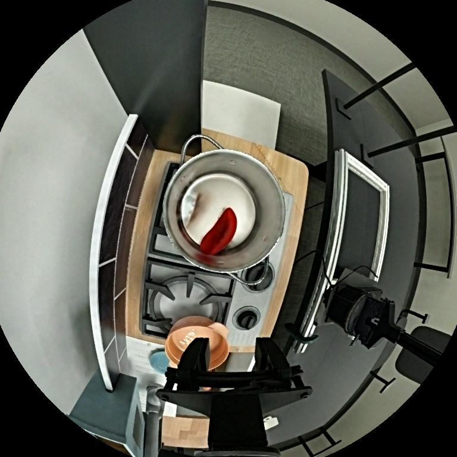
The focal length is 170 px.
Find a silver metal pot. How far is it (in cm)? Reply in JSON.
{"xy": [253, 210], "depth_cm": 23.5}
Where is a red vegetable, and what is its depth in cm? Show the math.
Location: (224, 232)
Edges: (205, 254), (235, 215)
Size in pixels = √((235 − 205)² + (254 − 215)²) = 49 px
Real size ≈ 6.3 cm
Distance = focal length × real size / size in pixels = 170 × 6.3 / 49 = 21.9 cm
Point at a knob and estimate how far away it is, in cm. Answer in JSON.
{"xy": [247, 317], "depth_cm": 24.9}
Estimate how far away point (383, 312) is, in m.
0.195
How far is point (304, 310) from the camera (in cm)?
33.8
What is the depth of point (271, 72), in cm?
91.0
